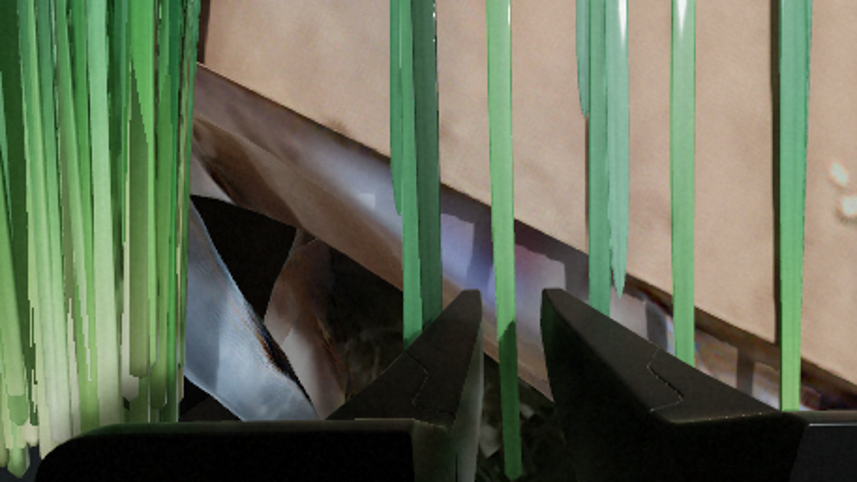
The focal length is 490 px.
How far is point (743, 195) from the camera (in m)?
0.116
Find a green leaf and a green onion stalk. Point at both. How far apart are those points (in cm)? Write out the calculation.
Green leaf: pixel (503, 199), depth ≈ 11.7 cm
Green onion stalk: pixel (612, 147), depth ≈ 11.3 cm
Difference across the image ≈ 2.7 cm
Depth difference = 11.7 - 11.3 = 0.4 cm
Total distance = sqrt(difference across the image^2 + depth difference^2) = sqrt(2.7^2 + 0.4^2) = 2.7 cm
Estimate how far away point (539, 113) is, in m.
0.116
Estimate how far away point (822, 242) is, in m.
0.116
